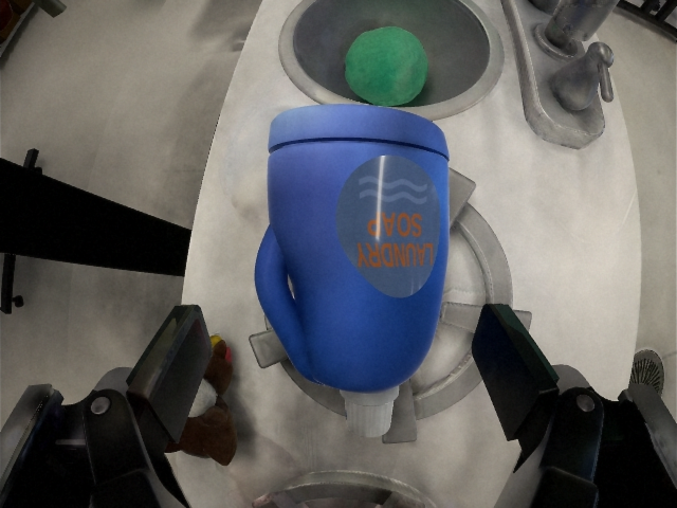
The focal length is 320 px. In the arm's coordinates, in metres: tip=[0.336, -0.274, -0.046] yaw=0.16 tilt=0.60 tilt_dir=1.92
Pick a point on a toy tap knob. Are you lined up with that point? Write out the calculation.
Toy tap knob: pixel (577, 94)
Spot straight below the gripper: (351, 303)
Error right in the image ≈ 0.134 m
Error up in the image ≈ 0.113 m
Image right, in the arm's axes = (cos(yaw), sin(yaw)) = (cos(0.16), sin(0.16)) = (0.987, 0.159)
Image up, in the arm's axes = (-sin(yaw), cos(yaw)) = (-0.159, 0.987)
Move = error right × image right + error up × image up = 0.134 × (0.987, 0.159) + 0.113 × (-0.159, 0.987) = (0.114, 0.133) m
Goal = tip + move = (0.336, -0.274) + (0.114, 0.133) = (0.450, -0.141) m
Distance to move = √(0.114² + 0.133²) = 0.175 m
Lined up (within 0.02 m)? 0.175 ≥ 0.02, so no
